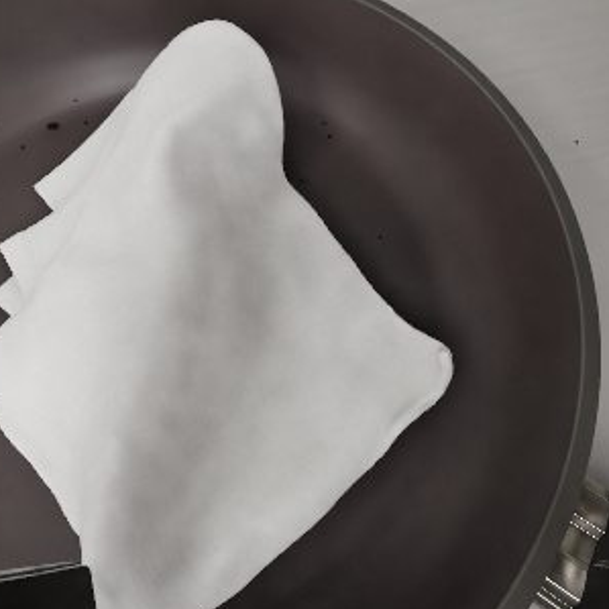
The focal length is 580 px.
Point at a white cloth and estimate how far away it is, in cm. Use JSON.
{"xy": [149, 300], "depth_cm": 18.1}
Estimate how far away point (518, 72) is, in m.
0.322
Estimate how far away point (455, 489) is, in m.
0.208
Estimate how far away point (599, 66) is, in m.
0.328
